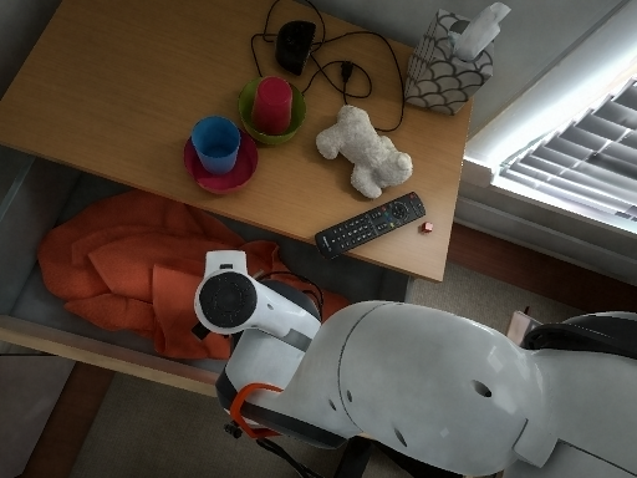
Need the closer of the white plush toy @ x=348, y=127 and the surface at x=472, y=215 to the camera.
The white plush toy @ x=348, y=127.
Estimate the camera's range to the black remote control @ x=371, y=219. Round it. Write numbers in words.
Sixty-eight centimetres.
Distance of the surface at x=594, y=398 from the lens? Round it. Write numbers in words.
Twenty-two centimetres.
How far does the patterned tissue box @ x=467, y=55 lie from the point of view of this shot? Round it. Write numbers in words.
Sixty-seven centimetres.
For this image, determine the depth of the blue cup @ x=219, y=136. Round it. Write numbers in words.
Sixty-five centimetres.
